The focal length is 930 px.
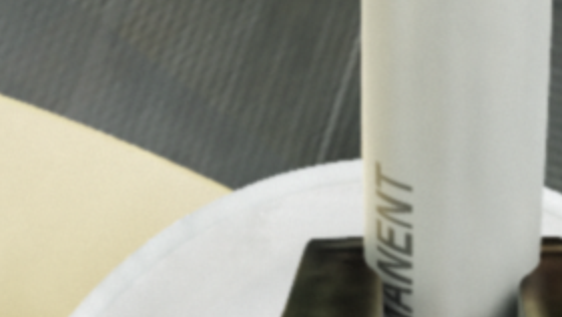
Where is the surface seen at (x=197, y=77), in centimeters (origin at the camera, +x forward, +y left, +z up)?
(99.4, 8.5, 8.5)

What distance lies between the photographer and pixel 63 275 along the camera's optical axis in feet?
0.767

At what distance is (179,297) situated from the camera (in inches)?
6.87

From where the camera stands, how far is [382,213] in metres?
0.074

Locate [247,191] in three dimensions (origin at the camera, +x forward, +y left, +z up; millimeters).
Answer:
(140, 5, -5)

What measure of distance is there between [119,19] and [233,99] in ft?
0.493

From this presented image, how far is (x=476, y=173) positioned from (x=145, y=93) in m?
0.945

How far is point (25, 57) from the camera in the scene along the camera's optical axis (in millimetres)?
1021

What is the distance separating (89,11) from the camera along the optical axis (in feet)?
3.344

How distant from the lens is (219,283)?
0.615 feet

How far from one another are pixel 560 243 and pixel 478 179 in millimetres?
18

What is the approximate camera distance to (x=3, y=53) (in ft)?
3.362

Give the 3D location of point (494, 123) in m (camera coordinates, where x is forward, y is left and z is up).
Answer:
(0.066, -0.016, 0.003)

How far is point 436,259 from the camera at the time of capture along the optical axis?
0.237ft

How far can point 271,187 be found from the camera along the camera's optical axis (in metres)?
0.139
